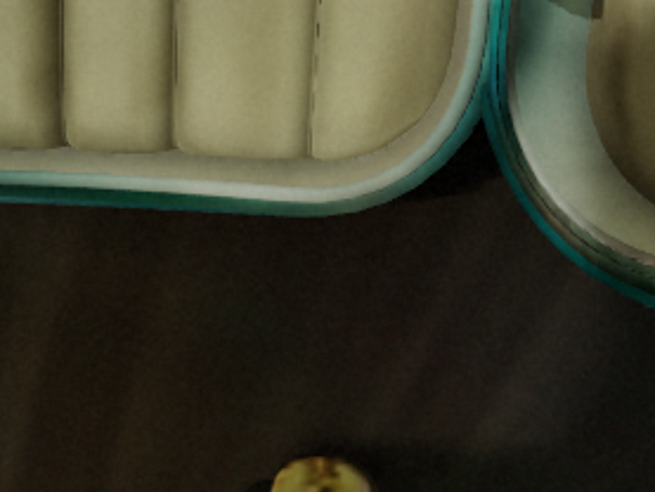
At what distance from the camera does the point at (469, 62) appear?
6.3 centimetres
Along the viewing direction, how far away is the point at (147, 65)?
7.2 centimetres
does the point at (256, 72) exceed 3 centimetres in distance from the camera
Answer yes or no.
yes
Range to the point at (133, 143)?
7.5 centimetres
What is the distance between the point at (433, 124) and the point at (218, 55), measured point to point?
2.3 centimetres
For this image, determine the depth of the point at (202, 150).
7.5 centimetres
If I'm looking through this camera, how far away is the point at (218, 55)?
7.1 centimetres
